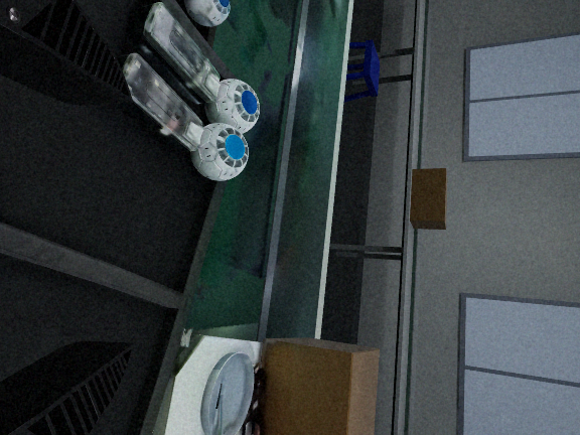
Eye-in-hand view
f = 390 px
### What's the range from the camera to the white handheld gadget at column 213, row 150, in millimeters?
around 421 mm

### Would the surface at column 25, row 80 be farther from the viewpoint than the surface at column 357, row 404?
no

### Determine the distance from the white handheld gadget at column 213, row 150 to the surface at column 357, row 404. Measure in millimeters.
around 418 mm

